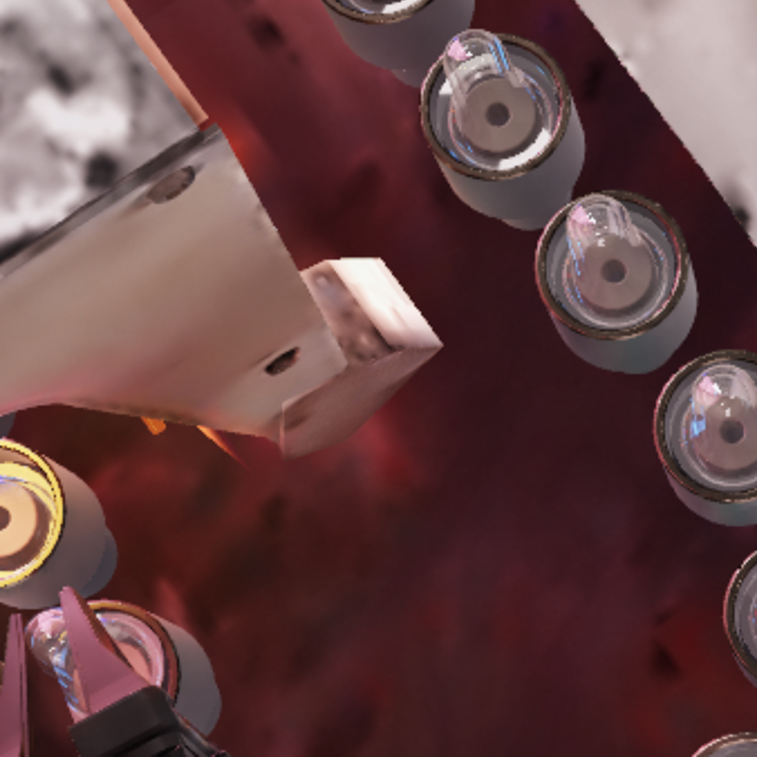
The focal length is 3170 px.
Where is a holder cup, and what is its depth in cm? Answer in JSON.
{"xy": [679, 307], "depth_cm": 80.5}
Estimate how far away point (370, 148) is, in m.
0.912
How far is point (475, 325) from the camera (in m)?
0.899
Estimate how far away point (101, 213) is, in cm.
56.5
